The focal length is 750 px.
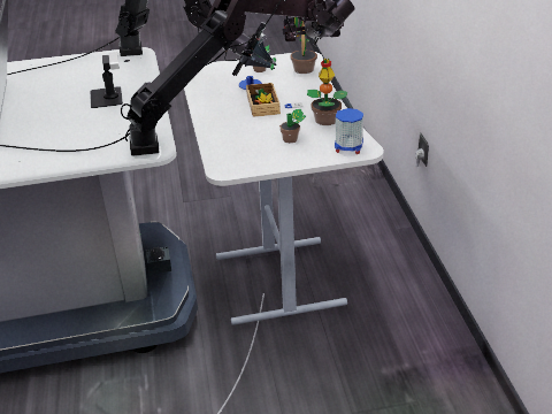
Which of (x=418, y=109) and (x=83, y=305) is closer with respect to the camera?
(x=83, y=305)

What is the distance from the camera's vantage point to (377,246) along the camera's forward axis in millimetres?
2684

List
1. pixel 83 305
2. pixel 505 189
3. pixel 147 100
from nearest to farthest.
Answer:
1. pixel 147 100
2. pixel 505 189
3. pixel 83 305

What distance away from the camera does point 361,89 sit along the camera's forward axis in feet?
10.703

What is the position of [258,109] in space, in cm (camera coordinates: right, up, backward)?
(-5.0, 27.3, -211.0)

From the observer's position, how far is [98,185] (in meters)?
2.049

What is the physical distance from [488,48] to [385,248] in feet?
3.071

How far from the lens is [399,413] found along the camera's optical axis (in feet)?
6.774

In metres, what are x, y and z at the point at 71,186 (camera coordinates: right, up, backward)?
(-0.550, 0.054, -2.034)

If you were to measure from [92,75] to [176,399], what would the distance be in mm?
964

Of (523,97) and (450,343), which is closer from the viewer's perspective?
(523,97)

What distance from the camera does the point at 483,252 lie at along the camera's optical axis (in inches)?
84.51

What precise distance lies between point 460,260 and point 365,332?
1.235 feet

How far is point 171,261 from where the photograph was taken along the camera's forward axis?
2440 mm

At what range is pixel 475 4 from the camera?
1.982m

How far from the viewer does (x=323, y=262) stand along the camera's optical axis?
8.602ft

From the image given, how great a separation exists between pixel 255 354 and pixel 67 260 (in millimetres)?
622
